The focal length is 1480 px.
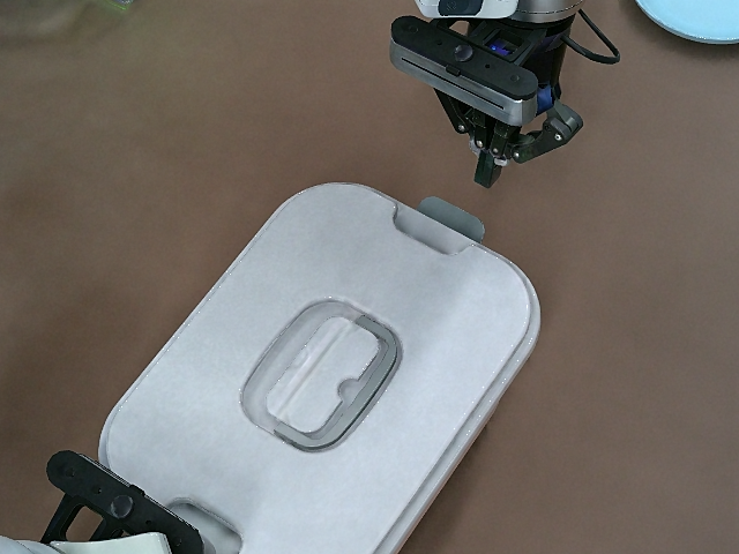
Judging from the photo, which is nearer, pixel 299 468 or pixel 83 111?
pixel 299 468

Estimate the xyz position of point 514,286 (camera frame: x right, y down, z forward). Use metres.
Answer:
(0.113, 0.008, 1.157)

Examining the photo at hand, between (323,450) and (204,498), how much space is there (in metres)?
0.095

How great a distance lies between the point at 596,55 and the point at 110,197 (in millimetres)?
552

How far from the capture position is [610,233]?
136.7 cm

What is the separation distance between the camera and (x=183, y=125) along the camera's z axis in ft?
4.787

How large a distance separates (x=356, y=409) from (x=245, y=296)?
13.3cm

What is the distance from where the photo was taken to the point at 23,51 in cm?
151.9

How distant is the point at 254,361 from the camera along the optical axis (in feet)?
3.741

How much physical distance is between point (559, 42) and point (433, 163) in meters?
0.366

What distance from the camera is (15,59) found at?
1.514 metres

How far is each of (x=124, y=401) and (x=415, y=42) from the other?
13.81 inches

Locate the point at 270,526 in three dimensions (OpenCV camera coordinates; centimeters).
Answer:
(-7.1, 18.0, 106.7)

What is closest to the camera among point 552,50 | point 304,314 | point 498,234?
point 552,50

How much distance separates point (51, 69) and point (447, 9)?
2.011 ft

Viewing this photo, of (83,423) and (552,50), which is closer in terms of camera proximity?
(552,50)

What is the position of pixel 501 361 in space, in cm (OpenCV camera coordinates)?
(10.0, 6.4, 112.5)

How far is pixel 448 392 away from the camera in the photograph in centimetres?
111.5

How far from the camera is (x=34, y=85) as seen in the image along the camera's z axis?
149.5cm

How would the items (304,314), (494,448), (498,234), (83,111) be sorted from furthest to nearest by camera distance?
(83,111)
(498,234)
(494,448)
(304,314)

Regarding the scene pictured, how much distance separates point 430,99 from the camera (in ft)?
4.784

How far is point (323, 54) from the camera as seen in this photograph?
58.86 inches

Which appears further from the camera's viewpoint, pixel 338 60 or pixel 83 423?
pixel 338 60
